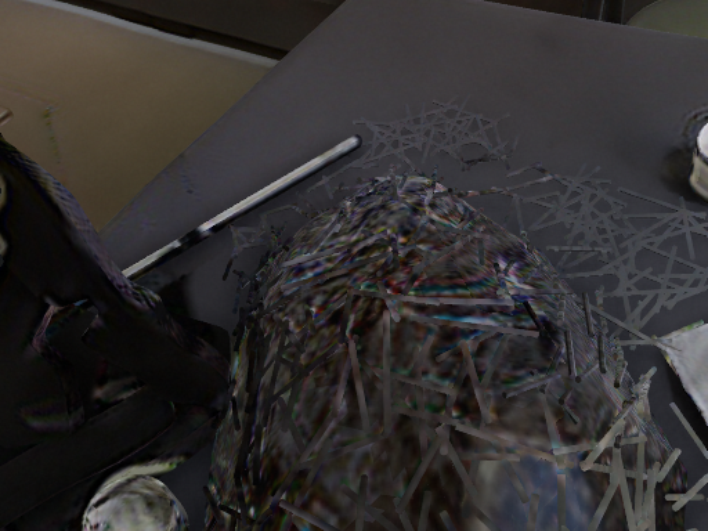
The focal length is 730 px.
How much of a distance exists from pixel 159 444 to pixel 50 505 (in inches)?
1.40

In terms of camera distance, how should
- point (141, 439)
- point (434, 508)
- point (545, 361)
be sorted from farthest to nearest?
point (141, 439) → point (545, 361) → point (434, 508)

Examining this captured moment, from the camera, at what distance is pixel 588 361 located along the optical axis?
0.673 feet

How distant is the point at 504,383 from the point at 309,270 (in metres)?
0.079

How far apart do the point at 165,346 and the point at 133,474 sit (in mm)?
46

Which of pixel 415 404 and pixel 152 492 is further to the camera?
pixel 152 492

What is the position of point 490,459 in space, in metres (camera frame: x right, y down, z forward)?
(0.031, 0.045, 0.168)

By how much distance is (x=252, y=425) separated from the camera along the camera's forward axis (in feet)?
0.700

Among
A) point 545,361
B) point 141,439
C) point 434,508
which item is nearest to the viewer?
point 434,508

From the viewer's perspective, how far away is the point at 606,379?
21.0cm

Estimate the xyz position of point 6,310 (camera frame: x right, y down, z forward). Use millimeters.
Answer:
(-101, 13, 212)

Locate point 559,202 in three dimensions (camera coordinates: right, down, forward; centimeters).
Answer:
(8.5, -2.6, 30.3)

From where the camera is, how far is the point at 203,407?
0.239m

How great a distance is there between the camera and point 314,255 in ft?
0.763

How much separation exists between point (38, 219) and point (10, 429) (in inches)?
2.96

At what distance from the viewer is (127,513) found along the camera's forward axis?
0.226 meters

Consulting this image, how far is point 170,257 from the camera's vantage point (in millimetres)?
301

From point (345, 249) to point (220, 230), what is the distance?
0.095 m

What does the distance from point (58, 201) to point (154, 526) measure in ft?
0.334

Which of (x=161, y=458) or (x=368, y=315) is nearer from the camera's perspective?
(x=368, y=315)

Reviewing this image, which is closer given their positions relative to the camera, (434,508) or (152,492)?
(434,508)

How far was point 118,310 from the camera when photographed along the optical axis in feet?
0.633

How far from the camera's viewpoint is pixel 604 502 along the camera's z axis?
0.176m
